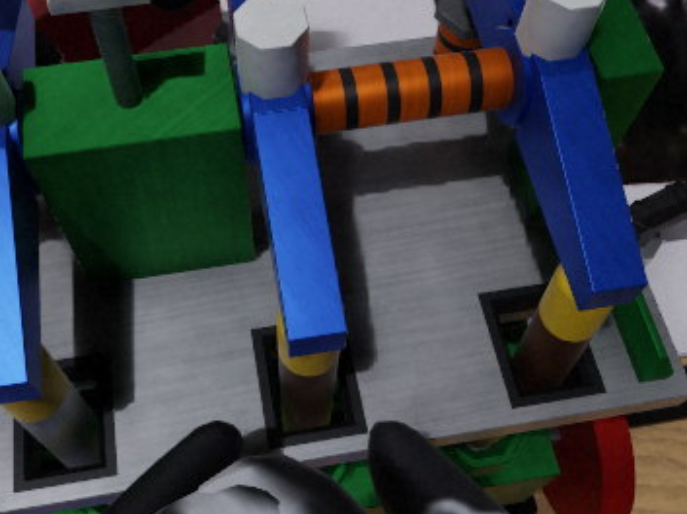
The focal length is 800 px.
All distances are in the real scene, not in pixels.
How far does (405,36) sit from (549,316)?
0.876ft

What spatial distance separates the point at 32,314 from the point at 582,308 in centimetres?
9.5

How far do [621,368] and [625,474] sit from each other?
0.240 feet

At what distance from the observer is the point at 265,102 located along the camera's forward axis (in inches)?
5.48

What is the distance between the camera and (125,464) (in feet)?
0.534

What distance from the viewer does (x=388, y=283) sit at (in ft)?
0.605

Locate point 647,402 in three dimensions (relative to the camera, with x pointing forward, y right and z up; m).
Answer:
(0.175, 0.064, -0.031)

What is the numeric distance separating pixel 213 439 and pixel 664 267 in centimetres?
26.5

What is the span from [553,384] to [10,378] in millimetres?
111

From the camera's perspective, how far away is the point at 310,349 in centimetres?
13.6

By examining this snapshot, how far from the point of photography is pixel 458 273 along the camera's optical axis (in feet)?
0.612

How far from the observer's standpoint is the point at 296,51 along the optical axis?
0.132m

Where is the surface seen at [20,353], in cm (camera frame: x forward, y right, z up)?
(12.6, -5.2, -1.5)

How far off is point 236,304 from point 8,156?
0.064 m

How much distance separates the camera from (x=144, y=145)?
0.451ft

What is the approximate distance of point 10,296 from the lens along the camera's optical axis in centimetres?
12.8

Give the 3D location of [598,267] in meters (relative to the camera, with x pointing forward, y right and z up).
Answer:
(0.139, 0.043, -0.002)

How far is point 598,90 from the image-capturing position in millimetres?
146
